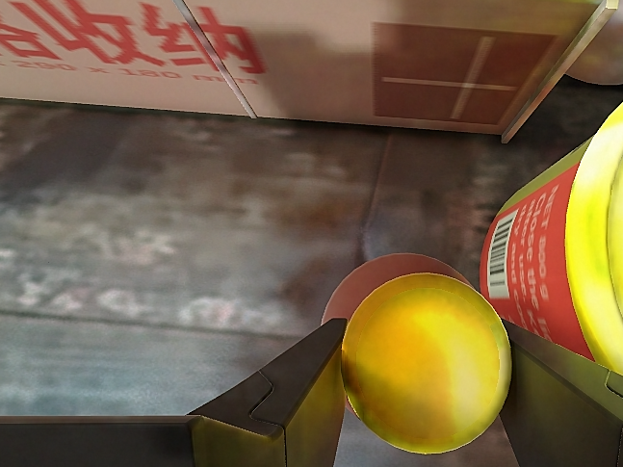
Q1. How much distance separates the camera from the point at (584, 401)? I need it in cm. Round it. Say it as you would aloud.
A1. six centimetres

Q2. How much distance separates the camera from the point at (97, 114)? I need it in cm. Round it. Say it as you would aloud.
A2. twenty-eight centimetres

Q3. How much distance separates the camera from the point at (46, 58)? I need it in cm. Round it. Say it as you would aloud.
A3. twenty-three centimetres

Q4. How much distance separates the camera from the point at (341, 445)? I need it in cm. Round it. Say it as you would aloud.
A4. twenty-three centimetres

